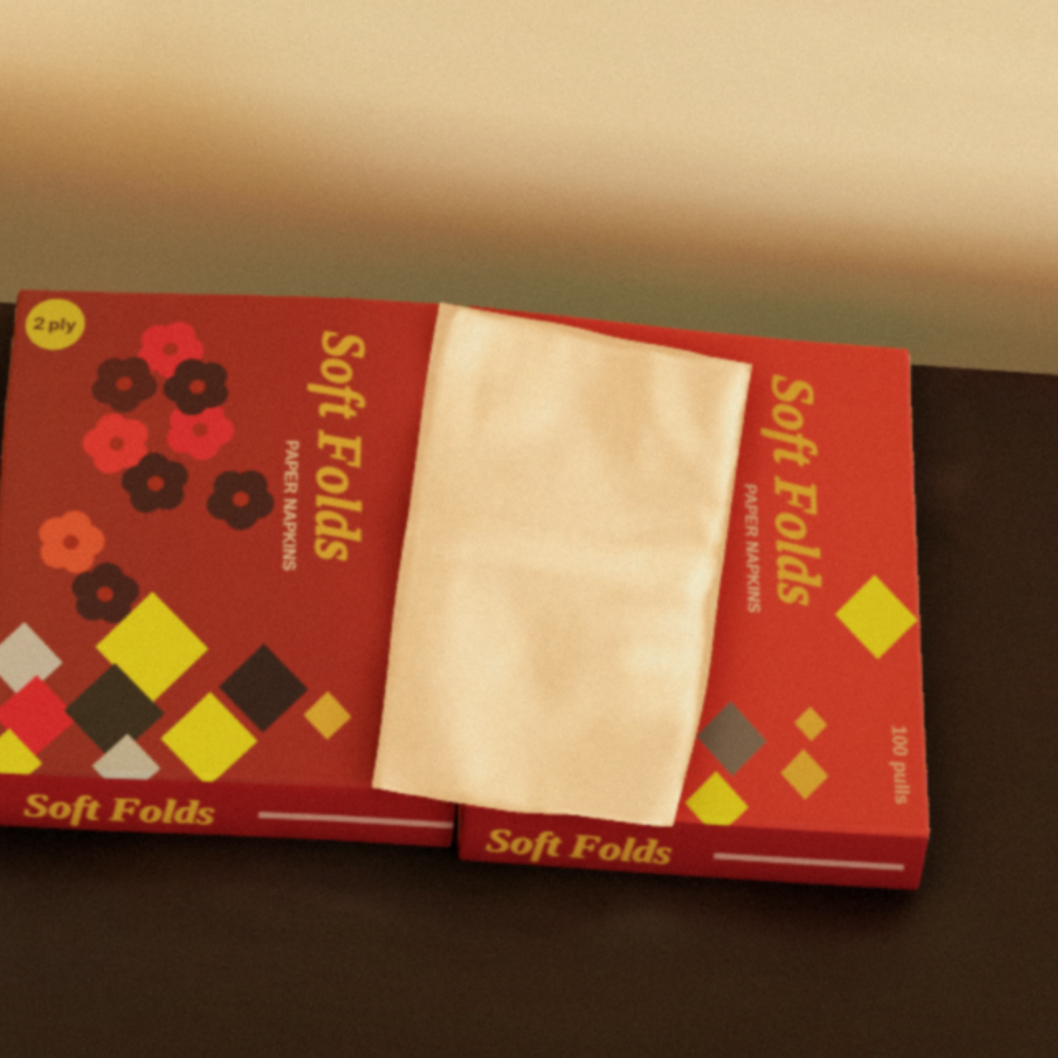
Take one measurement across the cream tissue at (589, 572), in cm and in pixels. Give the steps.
Physical size ≈ 7.2 cm
Opposite edges: (403, 546), (718, 591)
Size in the image = sqrt((718 - 403)^2 + (591 - 546)^2) = 318 px
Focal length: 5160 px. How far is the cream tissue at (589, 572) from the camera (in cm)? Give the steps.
Distance from the camera = focal length * physical size / size in the image = 5160 * 7.2 / 318 = 116.8 cm
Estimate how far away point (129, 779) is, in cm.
114.7
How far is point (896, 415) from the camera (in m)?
1.206
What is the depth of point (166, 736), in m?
1.152
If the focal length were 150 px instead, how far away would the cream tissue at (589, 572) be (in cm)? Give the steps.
Distance from the camera = focal length * physical size / size in the image = 150 * 7.2 / 318 = 3.4 cm
